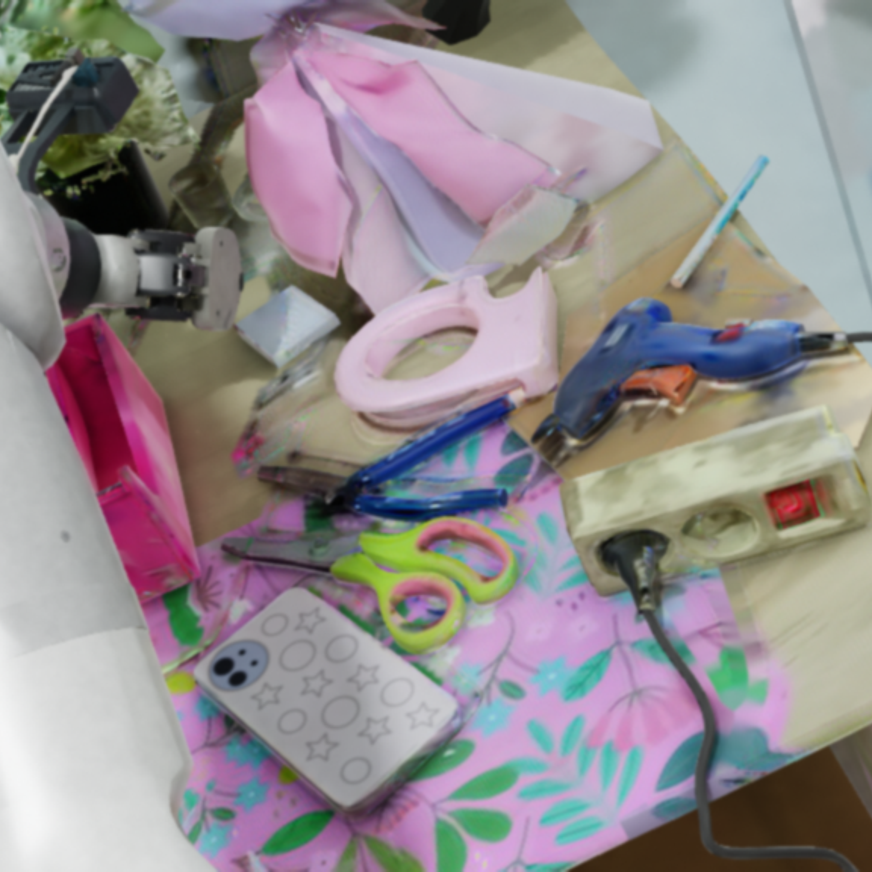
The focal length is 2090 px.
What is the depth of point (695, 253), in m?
1.23
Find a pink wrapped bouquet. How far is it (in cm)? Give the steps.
Pixel: (414, 123)
Edge pixels: (319, 272), (416, 15)
Size in pixels = sqrt((416 - 319)**2 + (272 - 15)**2) = 275 px
Physical size ~ 16.5 cm
Depth = focal length * physical size / size in pixels = 2090 * 16.5 / 275 = 125.4 cm
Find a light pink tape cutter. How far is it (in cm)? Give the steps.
Pixel: (479, 379)
Edge pixels: (336, 390), (557, 323)
Size in pixels = sqrt((557 - 336)**2 + (390 - 323)**2) = 231 px
Physical size ~ 13.7 cm
Depth = focal length * physical size / size in pixels = 2090 * 13.7 / 231 = 124.0 cm
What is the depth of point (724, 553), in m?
1.07
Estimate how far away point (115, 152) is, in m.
1.32
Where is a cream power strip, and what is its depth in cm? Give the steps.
Pixel: (765, 468)
Edge pixels: (574, 545), (858, 459)
Size in pixels = sqrt((858 - 574)**2 + (545 - 459)**2) = 297 px
Physical size ~ 14.7 cm
Depth = focal length * physical size / size in pixels = 2090 * 14.7 / 297 = 103.4 cm
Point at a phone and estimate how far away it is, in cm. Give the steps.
Pixel: (306, 665)
Edge pixels: (275, 755), (376, 639)
Size in pixels = sqrt((376 - 275)**2 + (755 - 639)**2) = 154 px
Physical size ~ 8.4 cm
Depth = focal length * physical size / size in pixels = 2090 * 8.4 / 154 = 114.0 cm
